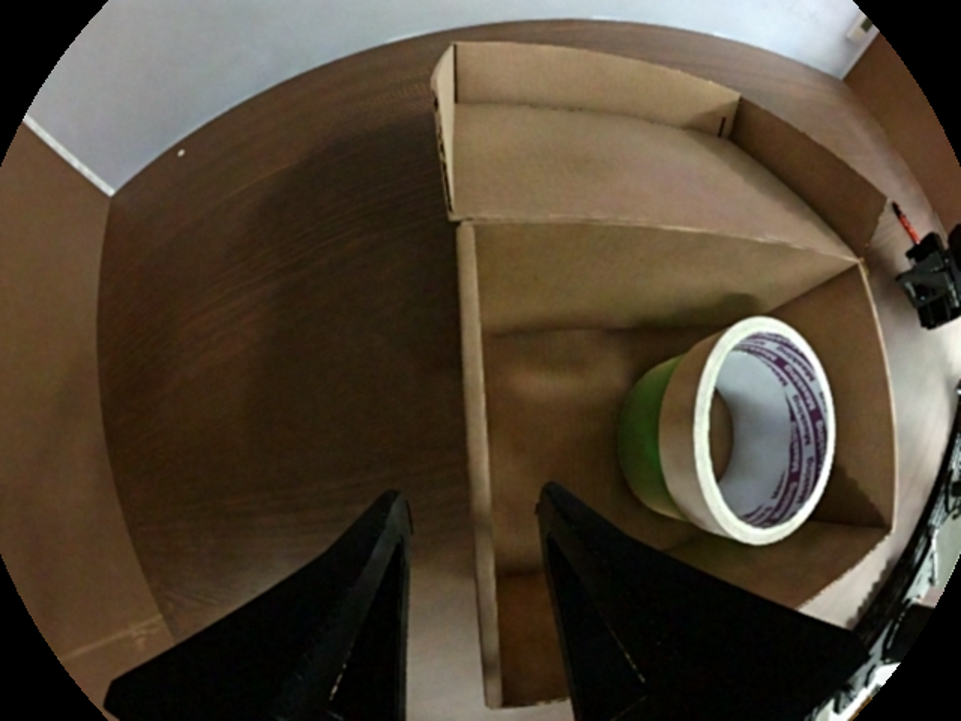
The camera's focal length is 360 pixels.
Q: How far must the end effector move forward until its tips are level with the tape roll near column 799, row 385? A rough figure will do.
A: 1 in
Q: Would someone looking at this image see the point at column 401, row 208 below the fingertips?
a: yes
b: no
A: b
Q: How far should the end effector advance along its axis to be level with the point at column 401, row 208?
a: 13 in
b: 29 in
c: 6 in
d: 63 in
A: c
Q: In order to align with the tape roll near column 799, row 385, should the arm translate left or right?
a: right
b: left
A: a
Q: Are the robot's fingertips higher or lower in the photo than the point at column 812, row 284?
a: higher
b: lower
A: b
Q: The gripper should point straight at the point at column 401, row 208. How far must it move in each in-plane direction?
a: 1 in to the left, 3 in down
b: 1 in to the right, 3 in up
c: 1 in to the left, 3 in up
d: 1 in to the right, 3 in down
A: c
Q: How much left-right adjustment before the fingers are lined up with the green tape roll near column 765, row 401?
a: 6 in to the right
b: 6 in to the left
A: a
